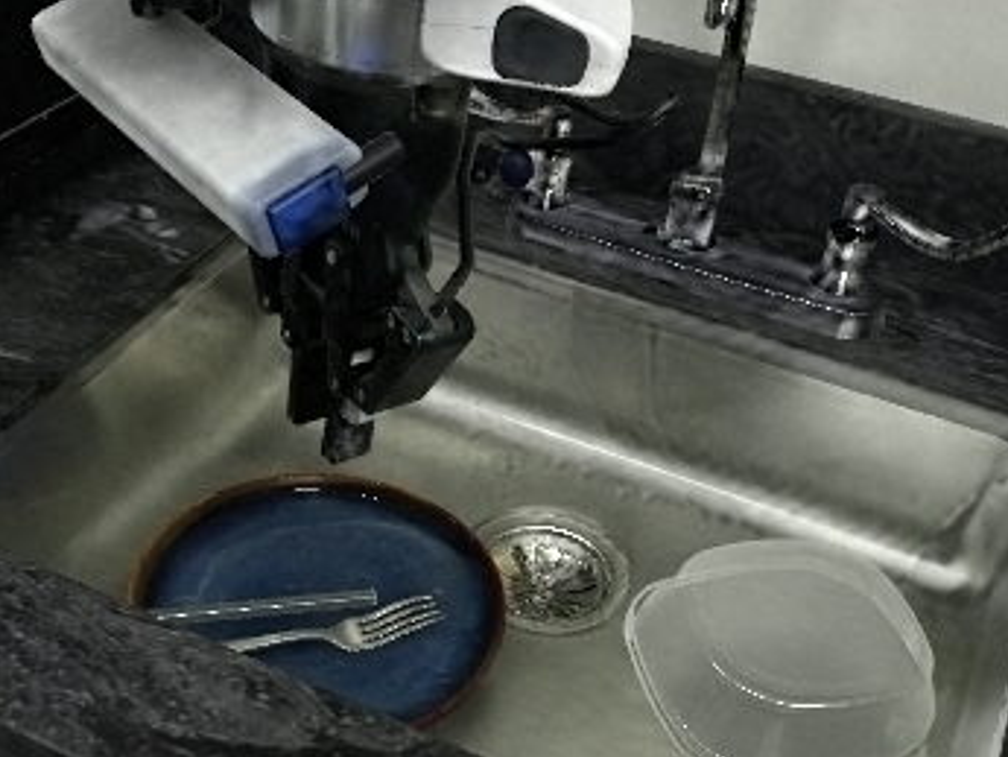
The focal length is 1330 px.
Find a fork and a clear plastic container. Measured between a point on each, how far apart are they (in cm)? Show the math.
Fork: pixel (352, 635), depth ≈ 78.5 cm
Clear plastic container: pixel (755, 638), depth ≈ 76.2 cm
Difference in the image plane ≈ 23.2 cm
Depth difference = 78.5 - 76.2 = 2.3 cm
Total distance = √(difference in the image plane² + depth difference²) = √(23.2² + 2.3²) = 23.3 cm
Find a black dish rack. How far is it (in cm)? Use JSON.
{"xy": [1, 127], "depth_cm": 81.7}
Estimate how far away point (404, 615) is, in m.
0.79
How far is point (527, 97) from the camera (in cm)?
95.1
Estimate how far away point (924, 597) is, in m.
0.85
